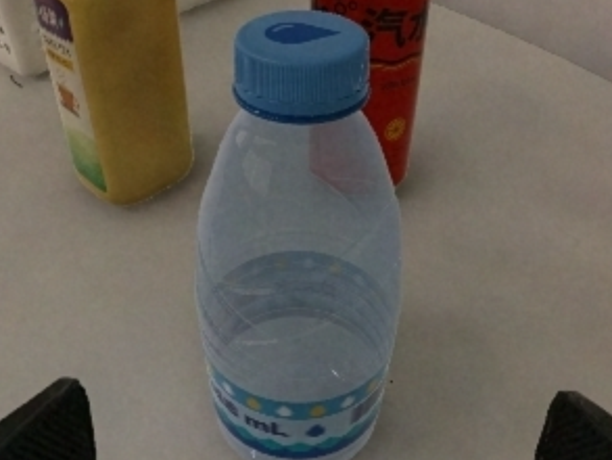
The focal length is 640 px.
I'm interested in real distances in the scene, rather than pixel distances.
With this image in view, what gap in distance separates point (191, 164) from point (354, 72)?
237mm

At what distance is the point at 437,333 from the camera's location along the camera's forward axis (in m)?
0.28

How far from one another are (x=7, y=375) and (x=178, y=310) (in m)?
0.09

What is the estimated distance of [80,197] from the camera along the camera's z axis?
0.35 m

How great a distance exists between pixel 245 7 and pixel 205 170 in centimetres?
24.9

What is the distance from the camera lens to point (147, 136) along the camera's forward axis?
32.6 cm

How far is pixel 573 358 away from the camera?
10.82 inches

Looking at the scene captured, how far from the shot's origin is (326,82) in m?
0.14

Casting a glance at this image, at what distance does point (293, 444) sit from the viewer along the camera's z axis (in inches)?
8.04

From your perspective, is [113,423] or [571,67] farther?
[571,67]

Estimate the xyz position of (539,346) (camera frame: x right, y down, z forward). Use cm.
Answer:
(10.8, 5.1, 28.0)

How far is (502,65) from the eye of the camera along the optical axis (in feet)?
1.59

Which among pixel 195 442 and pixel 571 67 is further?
pixel 571 67

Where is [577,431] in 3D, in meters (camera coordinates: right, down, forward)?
(0.049, 0.035, 0.104)

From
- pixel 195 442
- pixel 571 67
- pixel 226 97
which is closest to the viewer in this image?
pixel 195 442

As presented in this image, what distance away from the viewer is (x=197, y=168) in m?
0.37

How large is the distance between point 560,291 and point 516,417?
82 millimetres

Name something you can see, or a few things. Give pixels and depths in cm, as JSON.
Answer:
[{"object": "clear water bottle", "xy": [266, 247], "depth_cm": 15.6}, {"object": "yellow drink bottle", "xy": [99, 49], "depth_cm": 28.0}]
